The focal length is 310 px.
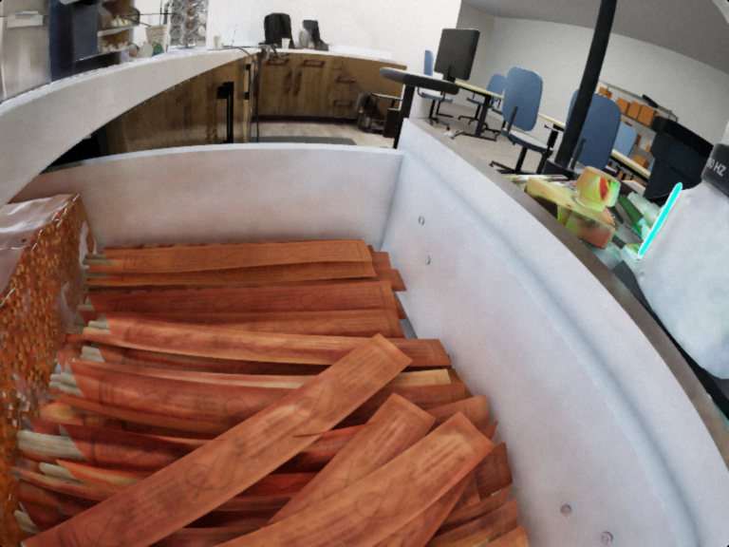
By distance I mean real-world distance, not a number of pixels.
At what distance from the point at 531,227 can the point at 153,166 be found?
23.8cm

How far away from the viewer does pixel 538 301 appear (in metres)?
0.119

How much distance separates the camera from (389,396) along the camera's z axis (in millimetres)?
141

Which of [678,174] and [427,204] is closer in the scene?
[427,204]

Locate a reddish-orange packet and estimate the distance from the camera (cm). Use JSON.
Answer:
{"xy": [391, 440], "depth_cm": 12.1}

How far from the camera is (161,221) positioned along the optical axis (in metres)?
0.205

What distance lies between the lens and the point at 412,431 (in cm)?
12.6

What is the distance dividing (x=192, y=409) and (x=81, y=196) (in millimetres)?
189

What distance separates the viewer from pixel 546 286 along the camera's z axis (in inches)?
5.01

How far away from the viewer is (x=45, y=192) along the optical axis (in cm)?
14.8

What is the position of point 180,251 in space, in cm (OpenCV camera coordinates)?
(-13.7, -1.7, 20.5)

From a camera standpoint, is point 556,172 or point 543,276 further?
point 556,172

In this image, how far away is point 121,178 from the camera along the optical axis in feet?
0.561

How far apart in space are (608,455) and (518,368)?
60 millimetres

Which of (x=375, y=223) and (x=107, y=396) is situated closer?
(x=107, y=396)

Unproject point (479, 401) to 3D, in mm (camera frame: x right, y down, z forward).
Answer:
(60, 67, 147)

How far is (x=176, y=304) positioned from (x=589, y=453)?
23.0cm

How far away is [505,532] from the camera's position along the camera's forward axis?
0.336 feet
